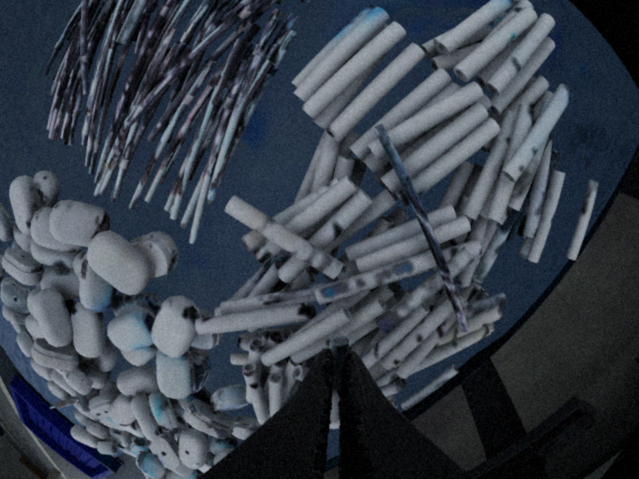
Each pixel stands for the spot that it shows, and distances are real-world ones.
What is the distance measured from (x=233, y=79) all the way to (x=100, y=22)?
7.4 centimetres

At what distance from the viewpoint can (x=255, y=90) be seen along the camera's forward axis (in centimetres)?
9.5

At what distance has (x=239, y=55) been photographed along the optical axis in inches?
3.49

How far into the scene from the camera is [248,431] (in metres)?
0.163

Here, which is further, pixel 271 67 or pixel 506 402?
pixel 506 402

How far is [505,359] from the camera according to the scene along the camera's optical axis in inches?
43.62

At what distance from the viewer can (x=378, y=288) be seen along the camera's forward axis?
110 millimetres

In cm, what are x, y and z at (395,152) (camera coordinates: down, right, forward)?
(-2.5, 2.2, 8.0)

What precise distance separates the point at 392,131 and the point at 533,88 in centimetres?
6.4

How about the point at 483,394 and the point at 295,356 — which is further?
the point at 483,394

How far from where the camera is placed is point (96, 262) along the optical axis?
0.100 metres

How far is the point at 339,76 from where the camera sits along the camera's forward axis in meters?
0.079

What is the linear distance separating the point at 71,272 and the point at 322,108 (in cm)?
15.8

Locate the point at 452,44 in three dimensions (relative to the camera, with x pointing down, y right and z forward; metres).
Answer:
(-0.062, 0.043, 0.073)

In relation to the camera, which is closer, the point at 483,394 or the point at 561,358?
the point at 483,394

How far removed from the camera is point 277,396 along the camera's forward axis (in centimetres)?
11.3

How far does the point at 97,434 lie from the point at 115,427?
0.083 feet
